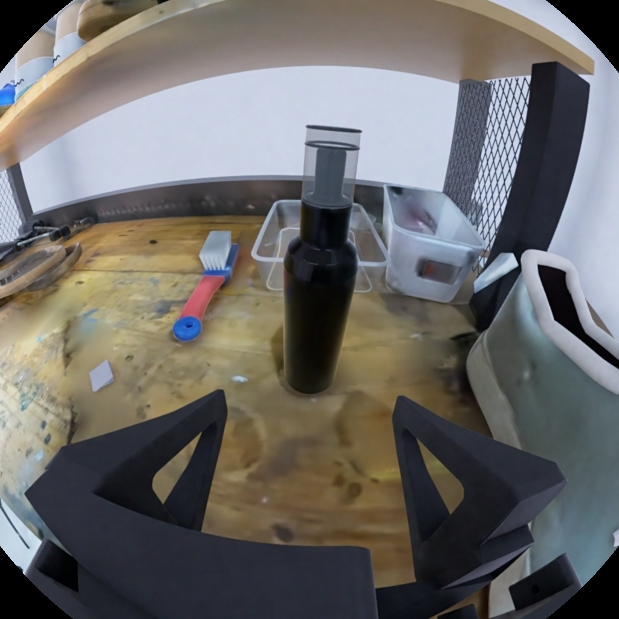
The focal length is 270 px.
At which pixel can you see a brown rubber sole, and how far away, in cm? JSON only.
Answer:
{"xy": [38, 263], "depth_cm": 26.9}

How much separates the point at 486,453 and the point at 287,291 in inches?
4.08

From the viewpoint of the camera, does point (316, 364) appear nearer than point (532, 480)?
No

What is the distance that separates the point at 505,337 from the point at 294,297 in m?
0.14

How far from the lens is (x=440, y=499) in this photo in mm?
75

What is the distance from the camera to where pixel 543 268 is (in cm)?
13.3

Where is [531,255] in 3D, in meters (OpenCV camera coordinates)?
(0.139, -0.034, 0.126)

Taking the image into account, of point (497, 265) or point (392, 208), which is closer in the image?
point (497, 265)

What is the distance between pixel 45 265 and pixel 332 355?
1.360ft

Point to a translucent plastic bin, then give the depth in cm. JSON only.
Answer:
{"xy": [425, 235], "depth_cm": 19.9}

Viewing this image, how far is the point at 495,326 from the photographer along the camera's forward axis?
0.515 feet

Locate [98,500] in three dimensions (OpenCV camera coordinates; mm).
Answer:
(-39, 35, 30)

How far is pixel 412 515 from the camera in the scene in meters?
0.07

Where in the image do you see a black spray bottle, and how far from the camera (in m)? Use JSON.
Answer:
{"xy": [305, 286], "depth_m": 0.115}

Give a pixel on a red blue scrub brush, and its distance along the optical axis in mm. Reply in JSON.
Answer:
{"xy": [219, 242], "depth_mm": 274}

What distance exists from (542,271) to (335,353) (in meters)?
0.16

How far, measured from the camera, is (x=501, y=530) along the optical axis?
37 millimetres

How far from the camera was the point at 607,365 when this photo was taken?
0.07 m

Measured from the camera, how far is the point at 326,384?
0.17m

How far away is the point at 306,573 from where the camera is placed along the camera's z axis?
26 millimetres

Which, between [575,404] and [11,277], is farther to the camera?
[11,277]
